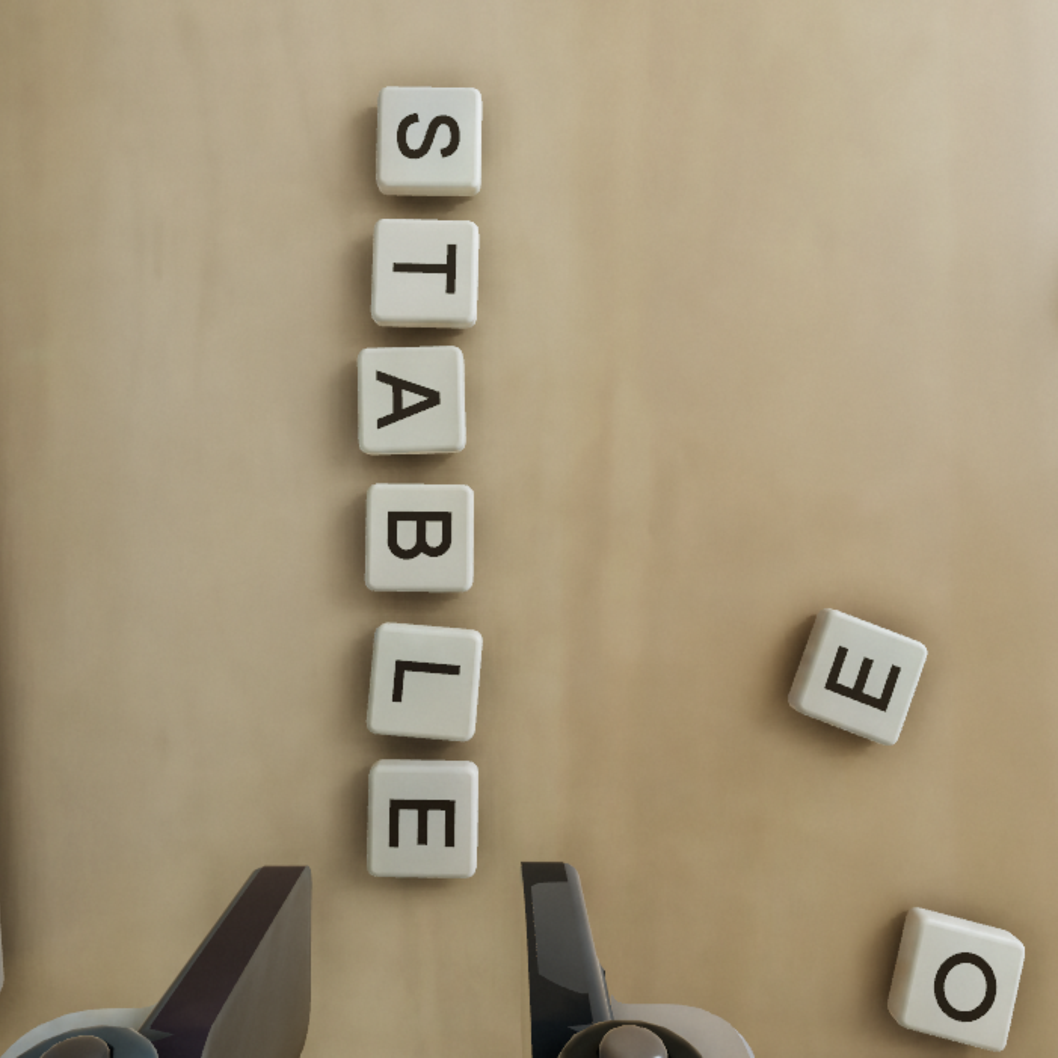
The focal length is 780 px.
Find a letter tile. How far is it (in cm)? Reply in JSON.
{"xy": [400, 411], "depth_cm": 13.8}
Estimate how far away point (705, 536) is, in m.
0.142
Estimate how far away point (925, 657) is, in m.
0.136
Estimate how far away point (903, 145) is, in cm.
14.6
